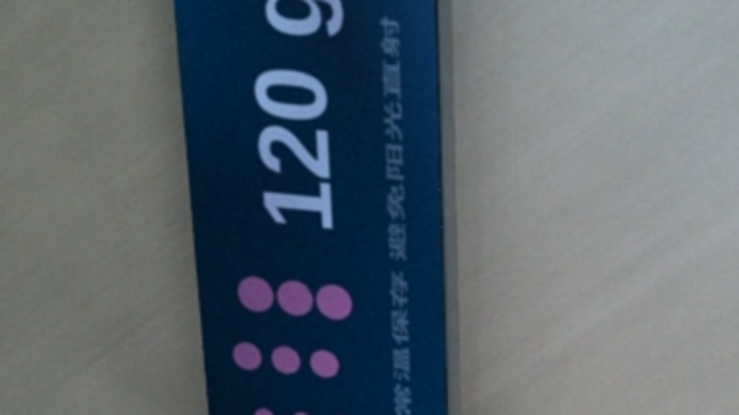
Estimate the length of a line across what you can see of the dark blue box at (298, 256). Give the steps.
True size ≈ 6.0 cm
Edge pixels: (195, 259), (457, 253)
Size in the image = √((457 - 195)² + (259 - 253)²) = 262 px
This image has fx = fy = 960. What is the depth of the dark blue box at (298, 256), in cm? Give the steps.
Distance = focal length × true size / size in the image = 960 × 6.0 / 262 = 22.0 cm
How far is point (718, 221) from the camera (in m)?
0.249
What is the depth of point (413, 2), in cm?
20.4
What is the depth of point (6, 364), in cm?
26.2
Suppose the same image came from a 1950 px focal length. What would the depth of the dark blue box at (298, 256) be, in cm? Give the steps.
Distance = focal length × true size / size in the image = 1950 × 6.0 / 262 = 44.7 cm
